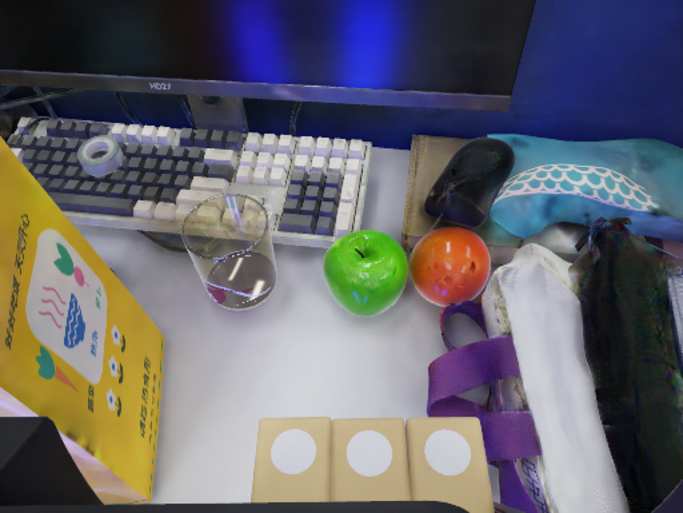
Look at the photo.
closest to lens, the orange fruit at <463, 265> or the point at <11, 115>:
the orange fruit at <463, 265>
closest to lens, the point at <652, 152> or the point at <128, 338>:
the point at <128, 338>
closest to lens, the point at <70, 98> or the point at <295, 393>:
the point at <295, 393>
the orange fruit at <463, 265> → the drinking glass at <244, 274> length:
7.7 in
